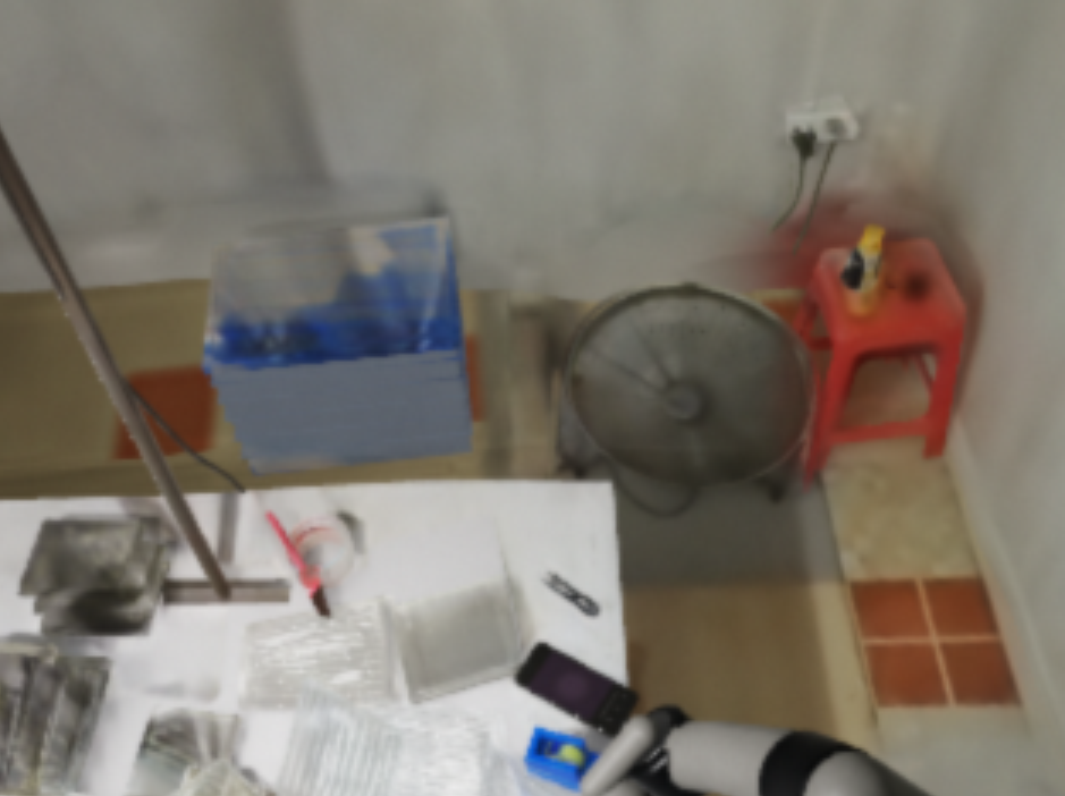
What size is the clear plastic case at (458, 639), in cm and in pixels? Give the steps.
Real span ≈ 17.4 cm
Opposite edges: (398, 657), (516, 622)
Span in pixels = √((516 − 398)² + (657 − 622)²) = 123 px
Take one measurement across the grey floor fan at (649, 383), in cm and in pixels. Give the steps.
Real span ≈ 56.7 cm
Opposite edges: (552, 379), (819, 391)
Span in pixels = √((819 − 552)² + (391 − 379)²) = 267 px
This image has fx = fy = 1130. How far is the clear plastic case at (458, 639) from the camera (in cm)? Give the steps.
Depth = focal length × real span ÷ span in pixels = 1130 × 17.4 ÷ 123 = 159.9 cm
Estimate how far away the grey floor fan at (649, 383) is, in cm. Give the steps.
Depth = focal length × real span ÷ span in pixels = 1130 × 56.7 ÷ 267 = 240.0 cm
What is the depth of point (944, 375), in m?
2.384
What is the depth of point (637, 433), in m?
2.472
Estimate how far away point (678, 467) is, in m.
2.509
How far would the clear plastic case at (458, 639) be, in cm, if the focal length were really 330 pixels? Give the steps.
Depth = focal length × real span ÷ span in pixels = 330 × 17.4 ÷ 123 = 46.7 cm
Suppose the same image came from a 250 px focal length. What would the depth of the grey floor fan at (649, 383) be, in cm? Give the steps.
Depth = focal length × real span ÷ span in pixels = 250 × 56.7 ÷ 267 = 53.1 cm
